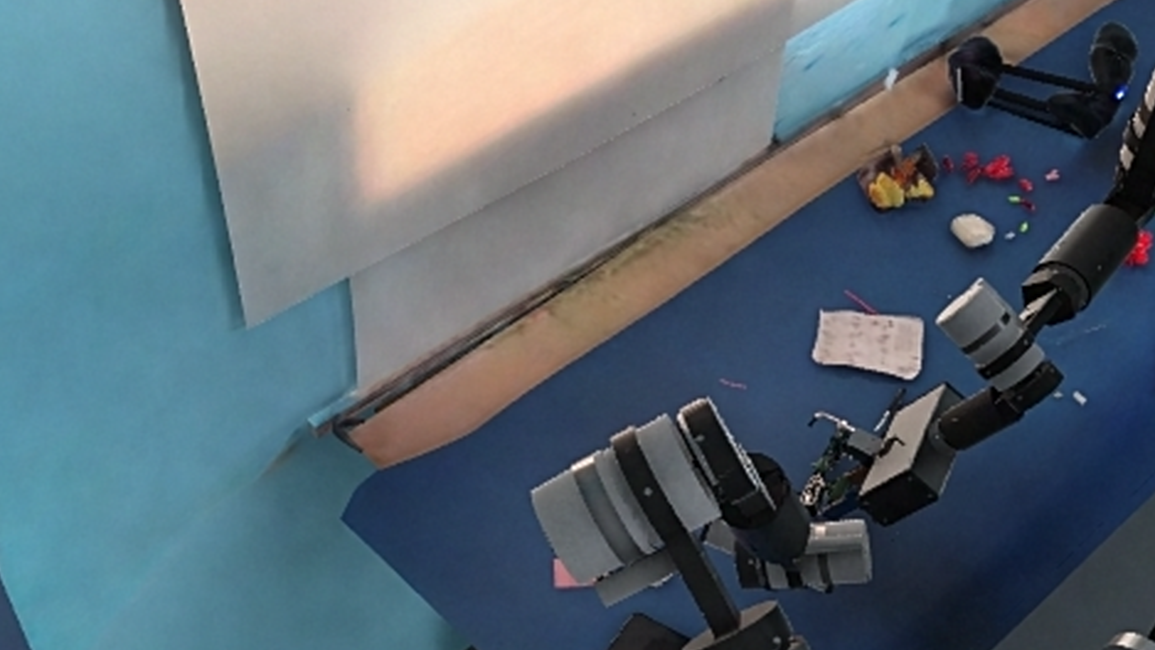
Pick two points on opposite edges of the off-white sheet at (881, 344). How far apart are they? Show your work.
Physical size ≈ 13.2 cm
Opposite edges: (817, 338), (920, 349)
Apparent size = √((920 − 817)² + (349 − 338)²) = 104 px
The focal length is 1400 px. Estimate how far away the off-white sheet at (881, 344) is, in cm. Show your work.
Distance from the camera = focal length × physical size / apparent size = 1400 × 13.2 / 104 = 177.7 cm
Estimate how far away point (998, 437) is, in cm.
174.2
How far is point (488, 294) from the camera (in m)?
1.843
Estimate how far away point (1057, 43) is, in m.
2.374
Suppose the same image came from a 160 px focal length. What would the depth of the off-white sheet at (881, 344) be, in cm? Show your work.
Distance from the camera = focal length × physical size / apparent size = 160 × 13.2 / 104 = 20.3 cm
